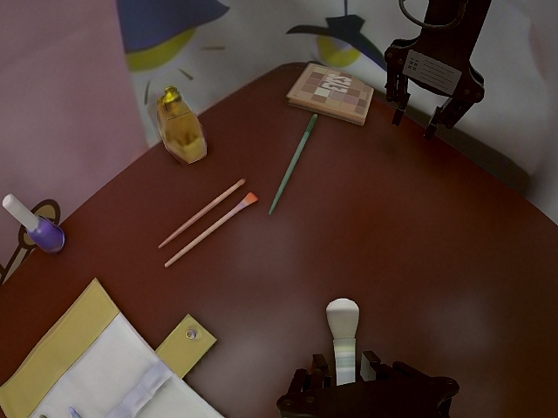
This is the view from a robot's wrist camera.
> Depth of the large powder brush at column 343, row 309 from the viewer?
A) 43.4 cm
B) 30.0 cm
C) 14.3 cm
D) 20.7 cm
D
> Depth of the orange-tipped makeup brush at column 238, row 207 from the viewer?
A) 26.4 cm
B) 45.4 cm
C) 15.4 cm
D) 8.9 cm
A
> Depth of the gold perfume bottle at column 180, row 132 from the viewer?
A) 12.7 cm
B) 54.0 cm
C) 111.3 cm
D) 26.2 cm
D
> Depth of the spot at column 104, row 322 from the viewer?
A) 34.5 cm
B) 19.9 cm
B
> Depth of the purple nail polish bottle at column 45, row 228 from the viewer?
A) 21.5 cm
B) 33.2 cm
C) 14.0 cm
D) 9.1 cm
A
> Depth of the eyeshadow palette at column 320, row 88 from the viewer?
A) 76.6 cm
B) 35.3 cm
B
